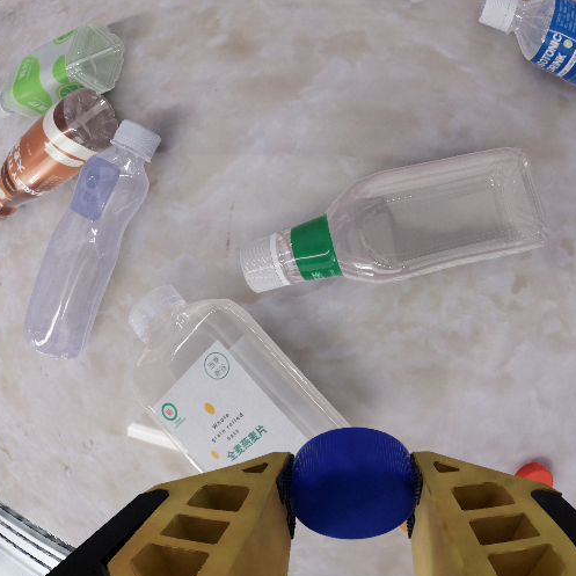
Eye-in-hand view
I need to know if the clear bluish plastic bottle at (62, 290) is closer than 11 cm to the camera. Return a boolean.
false
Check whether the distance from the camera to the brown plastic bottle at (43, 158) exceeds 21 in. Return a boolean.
false
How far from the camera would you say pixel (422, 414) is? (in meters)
0.218 m
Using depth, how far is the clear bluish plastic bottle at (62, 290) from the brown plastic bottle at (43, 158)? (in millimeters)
101 mm
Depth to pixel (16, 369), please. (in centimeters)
29.7 cm
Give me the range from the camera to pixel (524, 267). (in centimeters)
20.6 cm
